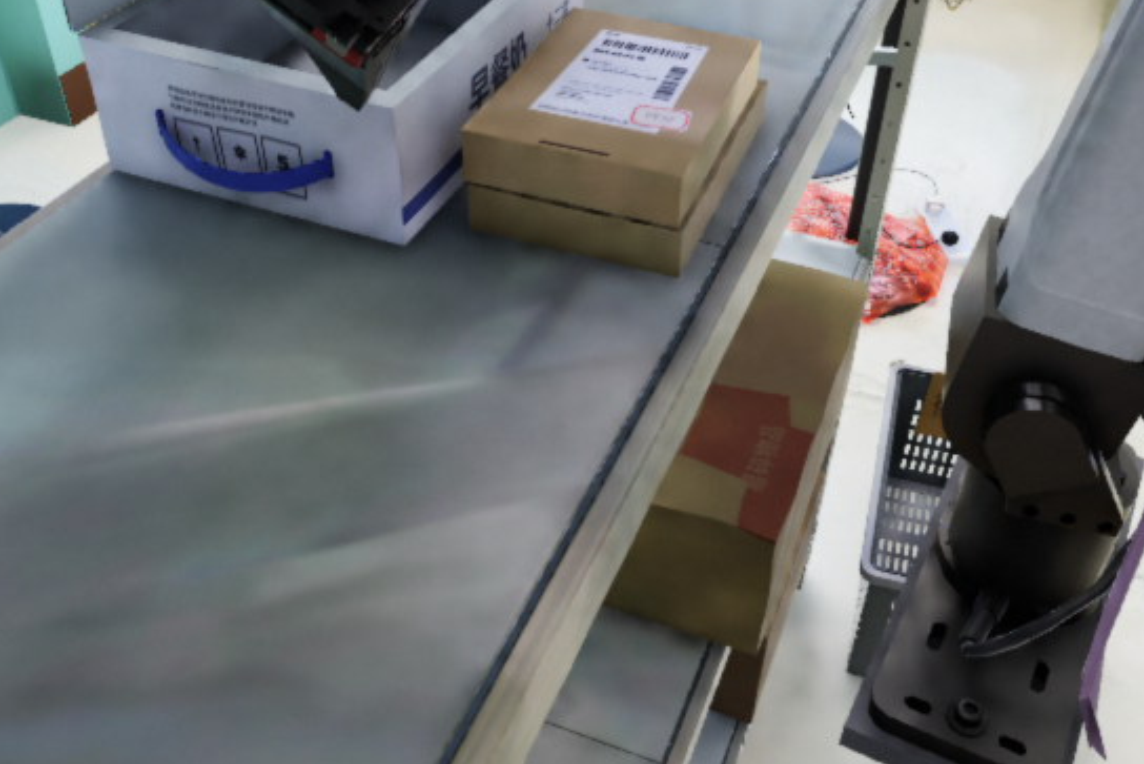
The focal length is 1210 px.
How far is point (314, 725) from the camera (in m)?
0.453
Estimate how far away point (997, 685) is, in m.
0.458
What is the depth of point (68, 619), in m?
0.486
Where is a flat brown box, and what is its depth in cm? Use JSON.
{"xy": [552, 226], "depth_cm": 69.0}
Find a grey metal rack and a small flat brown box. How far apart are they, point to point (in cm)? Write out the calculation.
Grey metal rack: pixel (585, 733), depth ≈ 107.5 cm
Small flat brown box: pixel (600, 93), depth ≈ 71.2 cm
Difference in the image plane ≈ 49.5 cm
Depth difference = 107.5 - 71.2 = 36.3 cm
Distance = sqrt(difference in the image plane^2 + depth difference^2) = sqrt(49.5^2 + 36.3^2) = 61.4 cm
